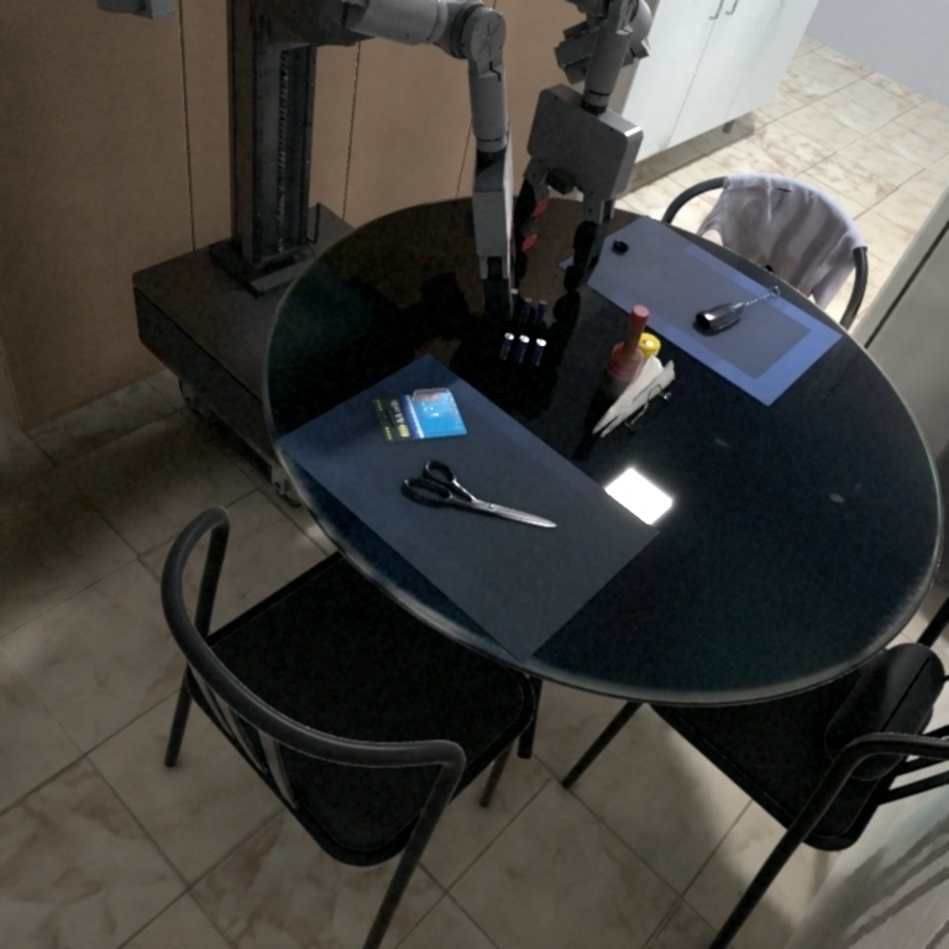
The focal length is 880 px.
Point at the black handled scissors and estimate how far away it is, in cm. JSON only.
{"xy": [485, 506], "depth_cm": 118.5}
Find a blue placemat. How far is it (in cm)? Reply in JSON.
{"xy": [488, 560], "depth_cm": 113.4}
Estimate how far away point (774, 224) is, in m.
1.91
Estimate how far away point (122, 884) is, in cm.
145.3
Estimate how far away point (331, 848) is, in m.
1.14
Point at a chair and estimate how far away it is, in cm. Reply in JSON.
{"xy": [854, 304], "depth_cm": 173.2}
